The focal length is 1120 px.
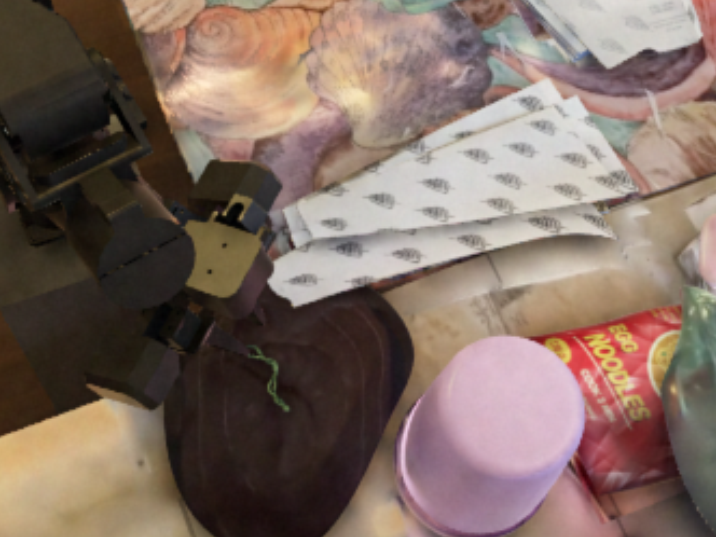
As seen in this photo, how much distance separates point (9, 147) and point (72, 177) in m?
0.038

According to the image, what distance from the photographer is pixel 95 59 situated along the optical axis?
0.658 metres

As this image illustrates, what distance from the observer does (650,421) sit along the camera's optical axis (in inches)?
33.21

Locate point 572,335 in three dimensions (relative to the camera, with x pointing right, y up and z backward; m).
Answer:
(0.170, -0.053, -0.881)

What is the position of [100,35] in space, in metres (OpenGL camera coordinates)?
(-0.424, 0.385, -1.844)

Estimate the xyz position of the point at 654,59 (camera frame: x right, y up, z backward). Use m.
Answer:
(0.281, 0.198, -1.043)

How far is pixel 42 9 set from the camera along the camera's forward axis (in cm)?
64.9

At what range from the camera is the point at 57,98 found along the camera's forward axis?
2.094 feet

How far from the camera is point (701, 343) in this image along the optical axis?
33.48 inches

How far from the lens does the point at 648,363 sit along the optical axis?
0.860 meters

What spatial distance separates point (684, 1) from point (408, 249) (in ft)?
1.282

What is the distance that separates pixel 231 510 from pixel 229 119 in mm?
344

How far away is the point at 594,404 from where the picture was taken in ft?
2.783

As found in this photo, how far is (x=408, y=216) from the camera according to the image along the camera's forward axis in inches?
35.94

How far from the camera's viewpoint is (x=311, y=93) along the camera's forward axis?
995 mm

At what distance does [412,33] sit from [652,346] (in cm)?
36.9
